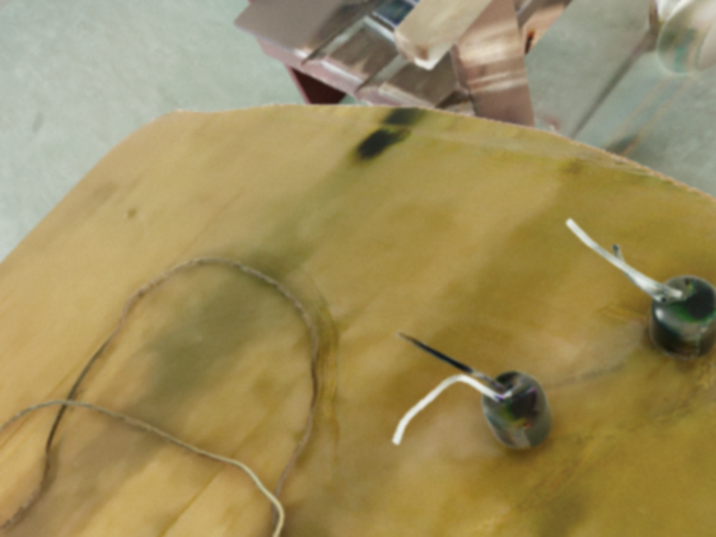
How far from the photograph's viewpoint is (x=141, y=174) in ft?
2.295

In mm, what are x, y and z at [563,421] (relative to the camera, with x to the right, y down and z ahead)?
(125, 94, 460)

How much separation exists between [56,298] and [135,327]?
3.84 inches

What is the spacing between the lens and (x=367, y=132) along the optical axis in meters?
0.632

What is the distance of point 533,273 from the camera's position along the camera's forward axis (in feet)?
1.699

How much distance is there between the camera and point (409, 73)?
51.31 inches

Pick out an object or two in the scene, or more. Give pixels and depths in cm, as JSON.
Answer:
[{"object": "wooden chair", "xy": [463, 15], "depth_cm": 106.6}, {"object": "small black cylinder", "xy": [527, 403], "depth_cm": 42.9}]

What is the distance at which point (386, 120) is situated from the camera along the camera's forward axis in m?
0.632

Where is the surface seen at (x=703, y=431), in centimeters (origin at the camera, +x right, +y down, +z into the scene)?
(19.6, 9.4, 43.2)

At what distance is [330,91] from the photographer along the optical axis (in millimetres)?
1832

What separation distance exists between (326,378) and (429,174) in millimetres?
178

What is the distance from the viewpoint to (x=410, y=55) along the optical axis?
107.3cm

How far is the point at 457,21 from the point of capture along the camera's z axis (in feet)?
3.487

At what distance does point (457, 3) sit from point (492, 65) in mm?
220
